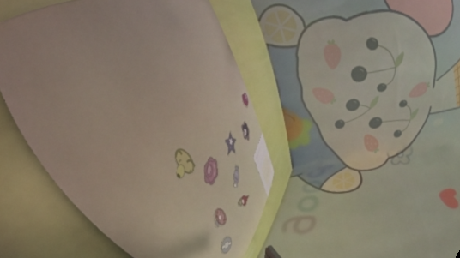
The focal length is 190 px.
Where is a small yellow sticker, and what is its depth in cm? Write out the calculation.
Pixel: (186, 167)
Edge pixels: (185, 148), (187, 175)
Size in the image = √((187 - 185)² + (175 - 148)²) = 27 px
True size ≈ 2.2 cm
Depth = focal length × true size / size in the image = 190 × 2.2 / 27 = 15.5 cm
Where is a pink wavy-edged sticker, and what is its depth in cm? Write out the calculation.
Pixel: (214, 165)
Edge pixels: (211, 156), (211, 185)
Size in the image = 185 - 156 = 29 px
True size ≈ 2.8 cm
Depth = focal length × true size / size in the image = 190 × 2.8 / 29 = 18.3 cm
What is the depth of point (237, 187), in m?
0.214
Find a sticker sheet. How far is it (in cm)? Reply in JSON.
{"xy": [113, 143], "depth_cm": 10.4}
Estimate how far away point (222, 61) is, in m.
0.225
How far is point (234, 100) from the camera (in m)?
0.235
